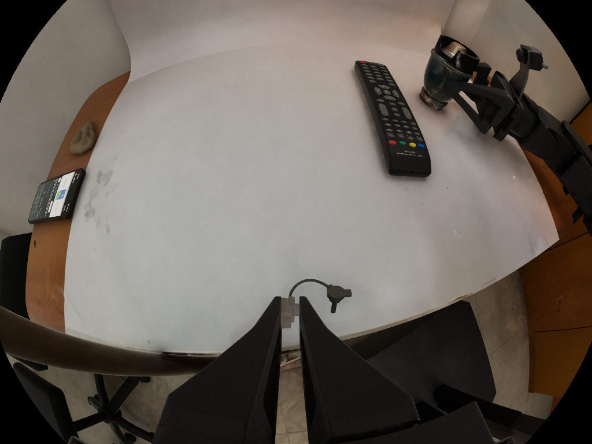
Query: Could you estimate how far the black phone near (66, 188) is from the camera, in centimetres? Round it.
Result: 18 cm.
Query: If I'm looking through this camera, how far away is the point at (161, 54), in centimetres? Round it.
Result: 28 cm.
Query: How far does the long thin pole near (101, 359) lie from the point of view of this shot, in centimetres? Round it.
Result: 7 cm.
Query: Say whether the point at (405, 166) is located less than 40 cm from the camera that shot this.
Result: Yes.
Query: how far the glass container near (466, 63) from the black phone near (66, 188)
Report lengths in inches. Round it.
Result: 21 in.
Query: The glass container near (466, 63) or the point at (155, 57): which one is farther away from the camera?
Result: The point at (155, 57).
